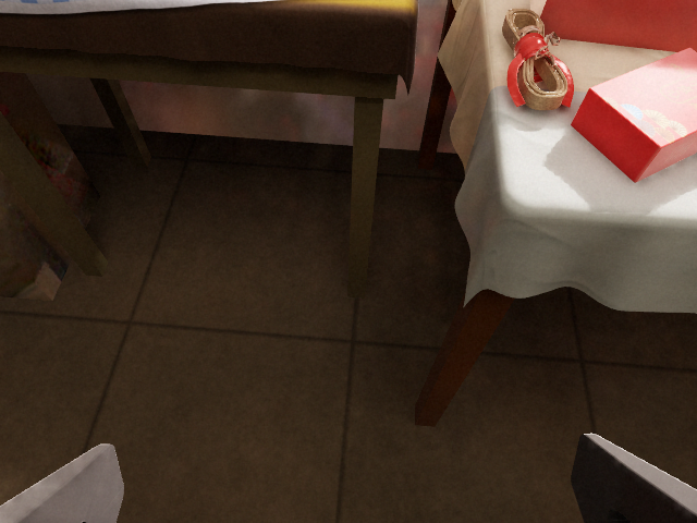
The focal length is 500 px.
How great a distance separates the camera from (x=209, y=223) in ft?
4.170

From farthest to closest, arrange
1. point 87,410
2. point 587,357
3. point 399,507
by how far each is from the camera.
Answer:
1. point 587,357
2. point 87,410
3. point 399,507

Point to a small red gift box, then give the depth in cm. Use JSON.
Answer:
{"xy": [639, 119], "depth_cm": 39.0}

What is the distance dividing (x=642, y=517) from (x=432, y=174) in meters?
1.332

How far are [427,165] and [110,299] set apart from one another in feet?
2.849

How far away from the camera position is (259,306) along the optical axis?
1147 millimetres

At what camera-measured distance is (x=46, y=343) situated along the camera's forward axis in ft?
3.570

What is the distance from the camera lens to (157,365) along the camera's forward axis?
1066 millimetres

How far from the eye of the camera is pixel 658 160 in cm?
39.3

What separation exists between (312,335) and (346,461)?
0.906 feet

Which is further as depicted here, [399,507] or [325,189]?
[325,189]

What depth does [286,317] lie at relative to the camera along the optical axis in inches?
44.61

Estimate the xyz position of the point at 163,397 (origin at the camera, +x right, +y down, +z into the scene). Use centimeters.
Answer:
(-38.0, 27.9, 103.0)

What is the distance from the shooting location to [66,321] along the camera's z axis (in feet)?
3.665

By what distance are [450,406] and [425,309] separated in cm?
22.5

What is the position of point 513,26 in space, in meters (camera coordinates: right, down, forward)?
(0.161, -0.229, 0.489)

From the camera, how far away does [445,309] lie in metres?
1.151

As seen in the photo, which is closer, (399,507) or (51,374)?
(399,507)
